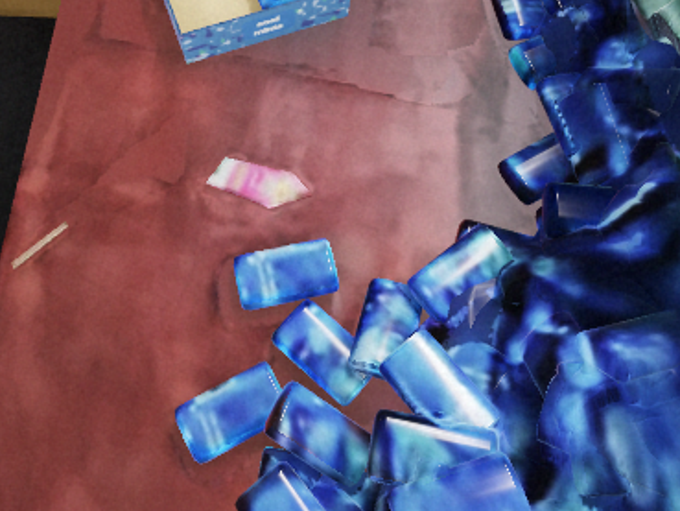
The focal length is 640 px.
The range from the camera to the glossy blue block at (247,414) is 38 cm.
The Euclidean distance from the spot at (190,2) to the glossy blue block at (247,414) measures 30 cm.
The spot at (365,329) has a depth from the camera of 39 cm.
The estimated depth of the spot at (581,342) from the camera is 32 cm.
